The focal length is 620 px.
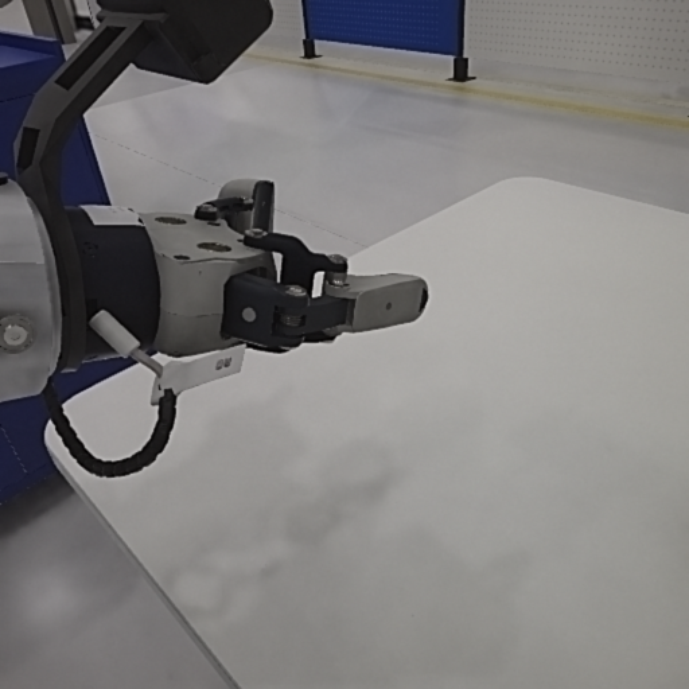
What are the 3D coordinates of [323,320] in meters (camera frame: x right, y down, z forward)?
(-0.008, -0.009, 0.237)

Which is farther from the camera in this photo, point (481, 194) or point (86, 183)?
point (86, 183)

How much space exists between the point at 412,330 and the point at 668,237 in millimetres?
285

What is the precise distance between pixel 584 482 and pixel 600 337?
0.495 ft

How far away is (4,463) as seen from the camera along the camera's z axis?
117.8cm

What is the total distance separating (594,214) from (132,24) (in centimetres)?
54.2

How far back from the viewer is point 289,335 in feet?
0.758

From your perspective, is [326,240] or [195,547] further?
[326,240]

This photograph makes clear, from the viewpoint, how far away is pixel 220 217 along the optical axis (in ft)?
0.920

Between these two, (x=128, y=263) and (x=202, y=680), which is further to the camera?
(x=202, y=680)

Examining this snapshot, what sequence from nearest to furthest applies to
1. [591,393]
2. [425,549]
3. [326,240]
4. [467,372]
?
[425,549] → [591,393] → [467,372] → [326,240]

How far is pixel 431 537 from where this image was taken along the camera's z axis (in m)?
0.332

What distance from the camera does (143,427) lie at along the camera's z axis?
16.51 inches

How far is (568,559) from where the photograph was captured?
316 millimetres

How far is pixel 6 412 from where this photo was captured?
1.142m

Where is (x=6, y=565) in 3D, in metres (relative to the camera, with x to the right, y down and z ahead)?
(-0.655, 0.429, 1.202)

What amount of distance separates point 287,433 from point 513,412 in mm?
149

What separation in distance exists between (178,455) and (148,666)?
2.627 ft

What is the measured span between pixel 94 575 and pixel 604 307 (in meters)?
1.060

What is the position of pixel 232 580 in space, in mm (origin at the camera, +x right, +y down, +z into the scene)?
(-58, 121, 319)

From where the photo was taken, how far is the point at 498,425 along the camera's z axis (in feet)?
1.303

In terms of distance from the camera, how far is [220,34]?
20.7cm

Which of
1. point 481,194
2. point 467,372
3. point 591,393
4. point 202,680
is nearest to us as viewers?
point 591,393
